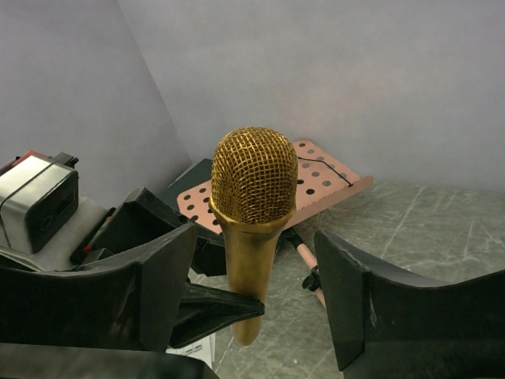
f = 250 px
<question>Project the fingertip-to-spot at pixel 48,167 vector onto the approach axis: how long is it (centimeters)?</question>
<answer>1.5 cm</answer>
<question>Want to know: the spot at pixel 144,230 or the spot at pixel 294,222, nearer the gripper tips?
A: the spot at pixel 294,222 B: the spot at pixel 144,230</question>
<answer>B</answer>
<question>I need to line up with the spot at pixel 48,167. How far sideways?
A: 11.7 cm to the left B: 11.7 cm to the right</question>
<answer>A</answer>
